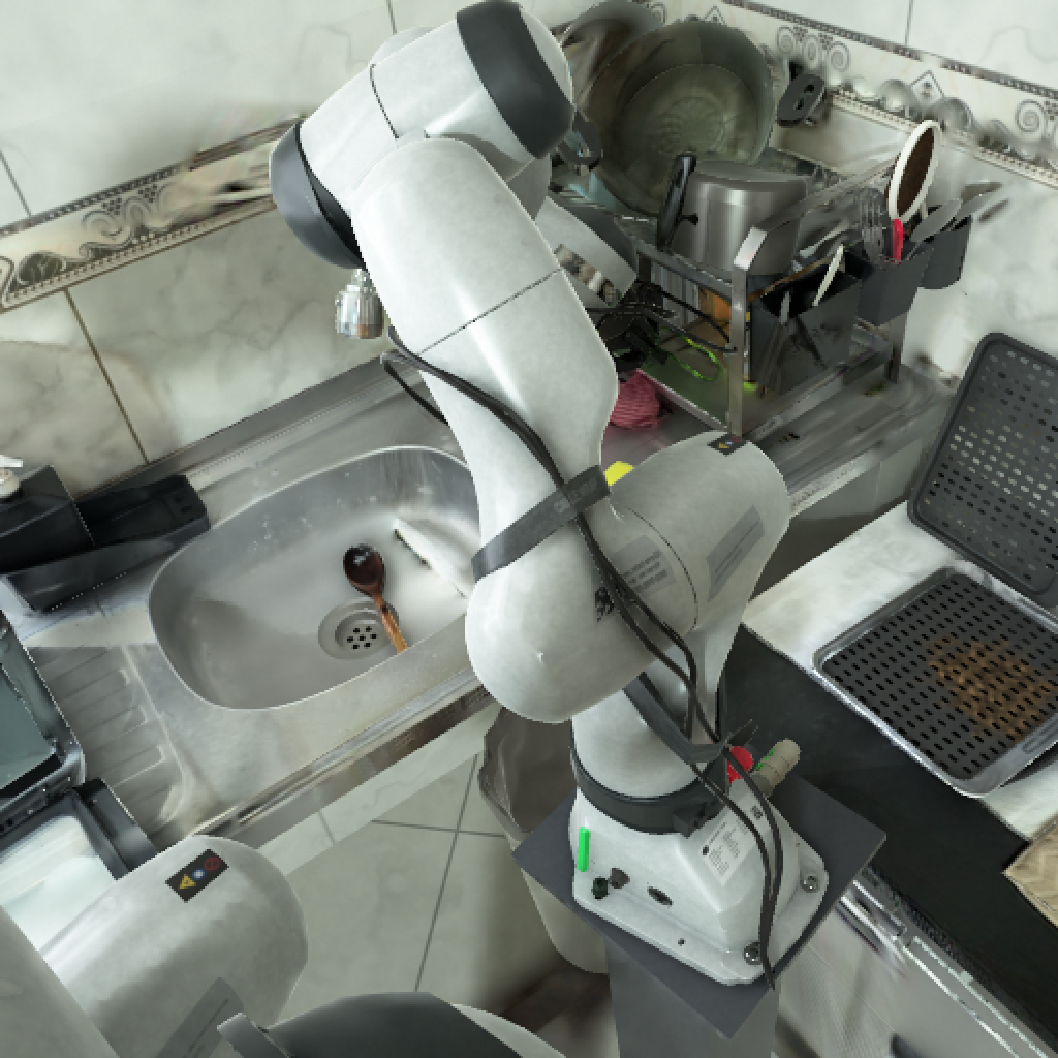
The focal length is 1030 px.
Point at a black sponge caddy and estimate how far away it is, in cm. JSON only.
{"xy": [160, 521], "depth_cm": 127.2}
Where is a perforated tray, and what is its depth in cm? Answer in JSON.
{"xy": [972, 788], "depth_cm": 103.4}
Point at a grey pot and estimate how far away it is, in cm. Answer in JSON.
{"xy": [699, 215], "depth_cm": 108.6}
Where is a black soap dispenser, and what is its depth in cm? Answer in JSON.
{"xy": [38, 517], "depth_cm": 114.3}
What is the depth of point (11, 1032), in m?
0.19
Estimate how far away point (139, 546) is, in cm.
123.0
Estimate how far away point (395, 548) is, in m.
1.39
